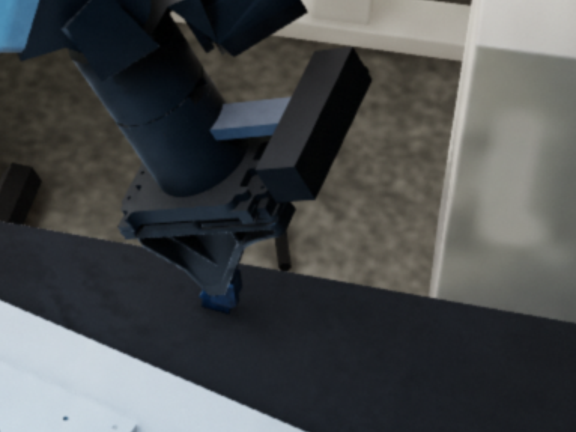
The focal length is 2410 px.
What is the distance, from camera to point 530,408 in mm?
1483

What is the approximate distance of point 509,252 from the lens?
2.13 meters

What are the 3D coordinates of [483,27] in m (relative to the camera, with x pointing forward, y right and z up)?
(1.973, 0.159, 0.153)

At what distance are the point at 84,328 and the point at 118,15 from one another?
33.5cm

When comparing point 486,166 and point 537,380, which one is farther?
point 486,166

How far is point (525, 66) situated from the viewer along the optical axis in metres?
1.97

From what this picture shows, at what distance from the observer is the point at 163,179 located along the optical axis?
4.351 feet

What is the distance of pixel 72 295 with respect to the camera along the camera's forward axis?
1524mm

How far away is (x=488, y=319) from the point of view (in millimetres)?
1531

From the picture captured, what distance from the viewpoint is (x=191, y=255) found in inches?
55.00

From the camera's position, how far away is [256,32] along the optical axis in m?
1.28

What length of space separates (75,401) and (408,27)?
55.28 inches

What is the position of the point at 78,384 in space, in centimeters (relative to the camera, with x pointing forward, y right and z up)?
(146.6, -12.8, -10.3)

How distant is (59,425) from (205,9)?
0.30 metres

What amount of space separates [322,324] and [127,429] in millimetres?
158

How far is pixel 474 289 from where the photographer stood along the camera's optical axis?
216.8 cm

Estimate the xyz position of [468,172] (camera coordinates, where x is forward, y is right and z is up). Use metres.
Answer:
(2.064, 0.154, 0.037)

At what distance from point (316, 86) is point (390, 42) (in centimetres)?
150.5

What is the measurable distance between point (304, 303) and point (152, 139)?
26.3 cm
